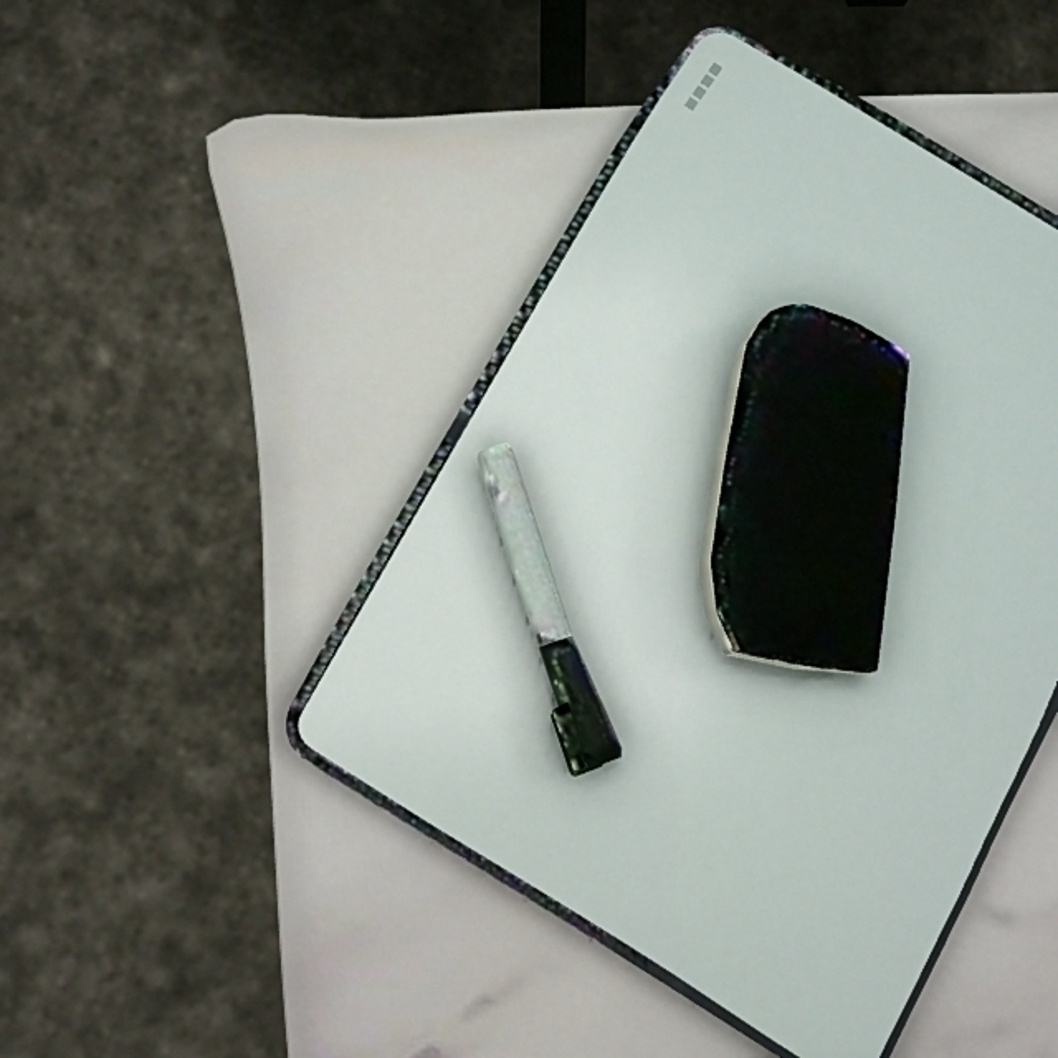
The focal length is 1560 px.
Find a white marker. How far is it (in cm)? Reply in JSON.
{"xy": [509, 518], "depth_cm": 51.0}
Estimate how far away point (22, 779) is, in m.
1.193
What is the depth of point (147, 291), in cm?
124.3
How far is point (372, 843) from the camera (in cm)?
51.2
